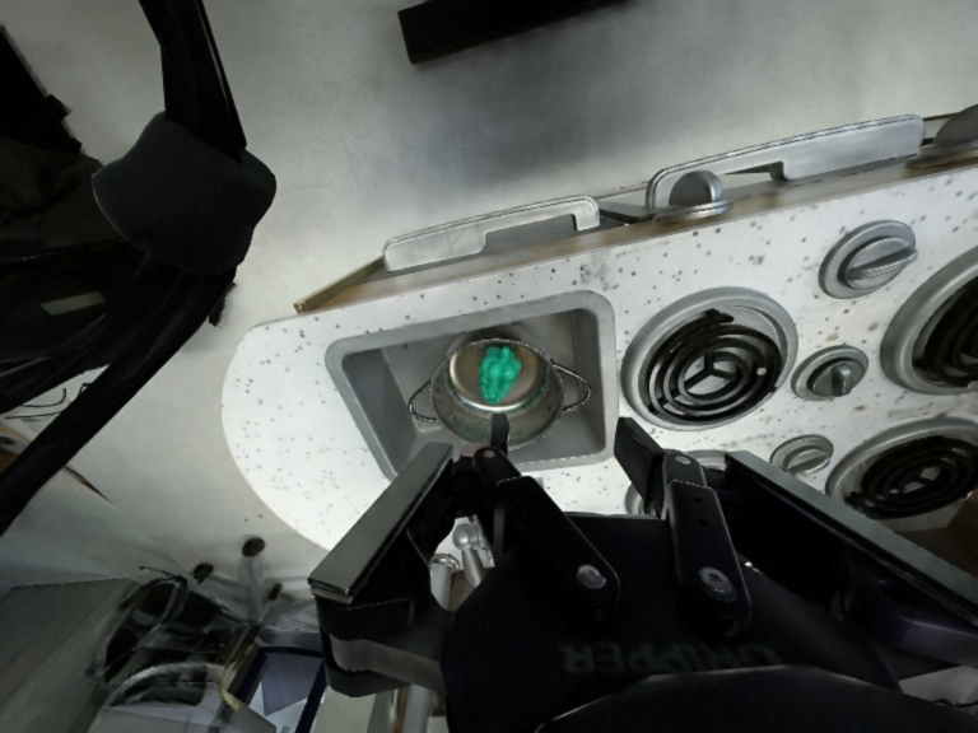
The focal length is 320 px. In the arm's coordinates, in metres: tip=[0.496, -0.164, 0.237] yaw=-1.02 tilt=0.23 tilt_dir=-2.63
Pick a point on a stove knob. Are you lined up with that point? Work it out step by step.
Stove knob: pixel (807, 458)
Where the gripper would land: (532, 308)
Gap right in the image ≈ 0.265 m
Gap up in the image ≈ -0.116 m
Image right, in the arm's axes = (cos(yaw), sin(yaw)) = (cos(-1.02), sin(-1.02)) = (0.523, -0.852)
Image up, in the arm's axes = (-sin(yaw), cos(yaw)) = (0.852, 0.523)
Move = gap right × image right + gap up × image up = 0.265 × (0.523, -0.852) + (-0.116) × (0.852, 0.523) = (0.040, -0.286) m
Target = tip + move = (0.496, -0.164) + (0.040, -0.286) = (0.536, -0.450) m
Length of the move = √(0.040² + (-0.286)²) = 0.289 m
Lined up (within 0.02 m)? 0.289 ≥ 0.02, so no
